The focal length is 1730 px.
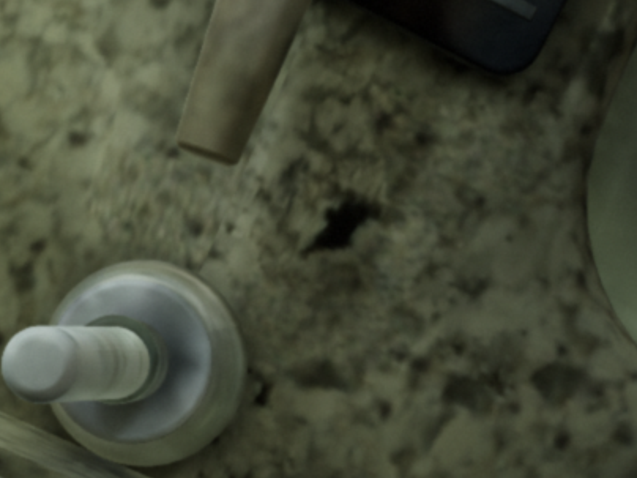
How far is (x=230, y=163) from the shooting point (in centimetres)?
58.4

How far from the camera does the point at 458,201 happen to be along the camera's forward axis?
627 millimetres

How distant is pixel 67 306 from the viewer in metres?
0.568

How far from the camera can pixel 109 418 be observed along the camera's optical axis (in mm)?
556

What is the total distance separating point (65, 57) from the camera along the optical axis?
0.626m

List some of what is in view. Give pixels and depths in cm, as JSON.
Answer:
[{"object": "brush", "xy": [147, 385], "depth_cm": 50.2}]

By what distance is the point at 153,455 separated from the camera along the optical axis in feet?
1.927

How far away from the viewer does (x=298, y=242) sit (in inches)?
24.57

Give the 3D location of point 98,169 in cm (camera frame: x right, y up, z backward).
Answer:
(-7.9, 2.5, -62.4)

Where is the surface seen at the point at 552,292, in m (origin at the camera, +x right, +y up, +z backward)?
(0.084, -0.019, -0.625)

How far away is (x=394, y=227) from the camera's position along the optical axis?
625 millimetres
